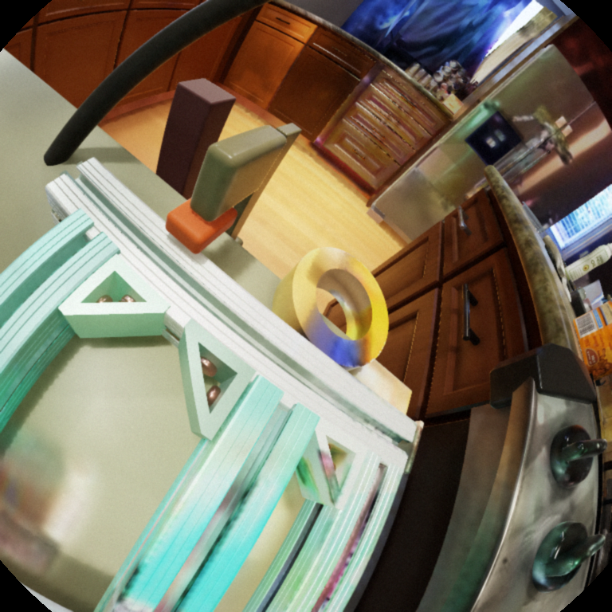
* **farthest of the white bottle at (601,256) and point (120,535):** the white bottle at (601,256)
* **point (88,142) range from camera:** 14.8 cm
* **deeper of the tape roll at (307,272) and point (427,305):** point (427,305)
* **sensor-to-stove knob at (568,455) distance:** 9.7 cm
